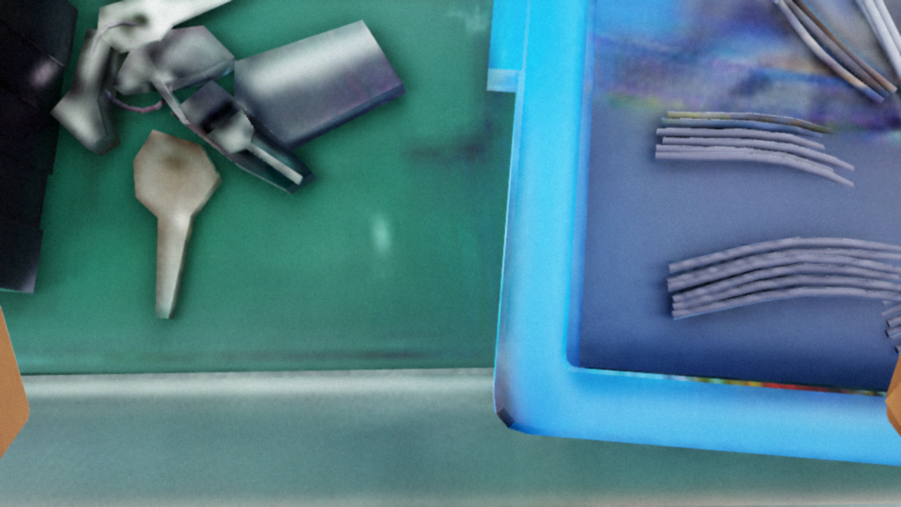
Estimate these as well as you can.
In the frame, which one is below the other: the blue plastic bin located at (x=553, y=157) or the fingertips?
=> the fingertips
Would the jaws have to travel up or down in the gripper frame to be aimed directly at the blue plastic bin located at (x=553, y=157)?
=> down
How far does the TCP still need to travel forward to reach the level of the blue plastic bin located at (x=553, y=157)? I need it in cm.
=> 11.4
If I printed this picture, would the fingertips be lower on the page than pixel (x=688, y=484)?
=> no
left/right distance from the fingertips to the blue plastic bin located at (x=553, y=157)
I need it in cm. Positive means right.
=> 2.3
